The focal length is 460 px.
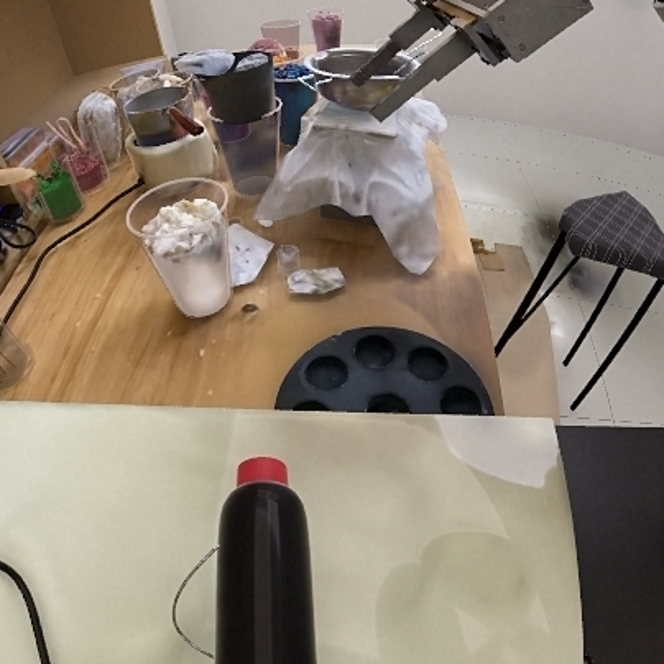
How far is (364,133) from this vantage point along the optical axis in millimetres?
460

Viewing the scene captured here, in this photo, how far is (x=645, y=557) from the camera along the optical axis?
601 mm

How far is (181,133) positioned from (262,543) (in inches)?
22.76

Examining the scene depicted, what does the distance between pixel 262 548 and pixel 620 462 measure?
2.677 feet

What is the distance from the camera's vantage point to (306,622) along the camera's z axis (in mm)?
134

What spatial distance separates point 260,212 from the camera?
50.0cm

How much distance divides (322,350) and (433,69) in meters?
0.254

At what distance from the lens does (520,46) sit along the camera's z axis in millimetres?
258

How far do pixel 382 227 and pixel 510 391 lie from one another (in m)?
0.886

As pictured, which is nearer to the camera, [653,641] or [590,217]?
[653,641]

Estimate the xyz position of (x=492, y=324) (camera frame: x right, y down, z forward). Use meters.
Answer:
(0.492, -0.033, 1.365)

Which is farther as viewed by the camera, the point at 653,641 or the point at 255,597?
the point at 653,641

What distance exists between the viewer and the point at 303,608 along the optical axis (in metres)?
0.136

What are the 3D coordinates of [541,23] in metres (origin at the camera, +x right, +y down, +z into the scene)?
(0.147, -0.209, 0.244)

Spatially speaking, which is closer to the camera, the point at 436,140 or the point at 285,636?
the point at 285,636

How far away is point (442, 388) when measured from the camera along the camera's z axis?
38.8cm

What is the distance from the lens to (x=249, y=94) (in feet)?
1.556

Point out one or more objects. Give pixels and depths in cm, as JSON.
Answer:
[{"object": "green jar", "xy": [56, 179], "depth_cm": 54.7}, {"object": "chair", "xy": [630, 225], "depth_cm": 81.6}, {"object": "crumpled white sheet", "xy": [391, 175], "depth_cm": 47.0}]
